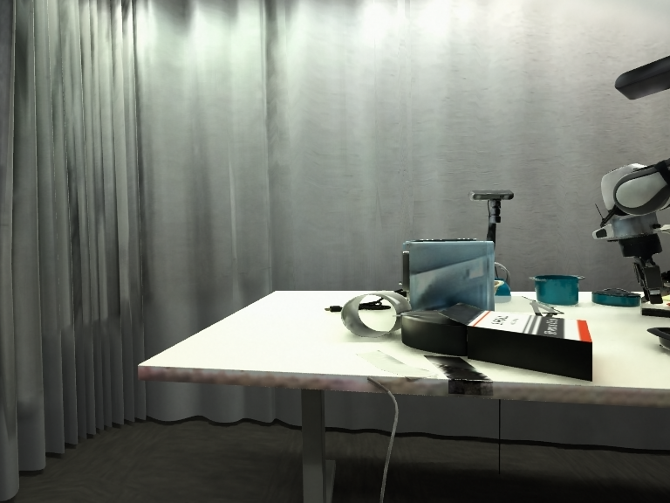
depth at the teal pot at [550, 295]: 1.06 metres.
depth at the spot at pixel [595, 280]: 1.57 metres.
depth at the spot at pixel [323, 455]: 0.95 metres.
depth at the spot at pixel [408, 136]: 1.62 metres.
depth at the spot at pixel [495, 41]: 1.58 metres.
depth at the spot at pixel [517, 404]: 1.61 metres.
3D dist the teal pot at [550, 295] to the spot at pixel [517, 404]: 0.83 metres.
